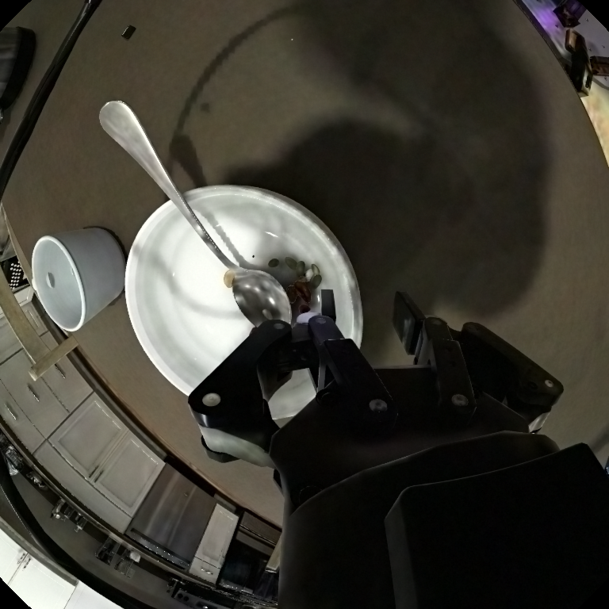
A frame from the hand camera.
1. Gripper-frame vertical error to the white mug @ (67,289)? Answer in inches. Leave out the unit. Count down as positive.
0.4
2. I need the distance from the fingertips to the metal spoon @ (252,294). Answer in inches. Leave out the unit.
3.4
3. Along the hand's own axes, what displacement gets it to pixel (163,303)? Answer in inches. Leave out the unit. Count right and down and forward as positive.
[-5.9, 0.6, 1.2]
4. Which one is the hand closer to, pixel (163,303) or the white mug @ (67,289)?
pixel (163,303)
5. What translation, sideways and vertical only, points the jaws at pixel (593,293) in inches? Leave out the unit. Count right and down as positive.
[10.0, -0.3]
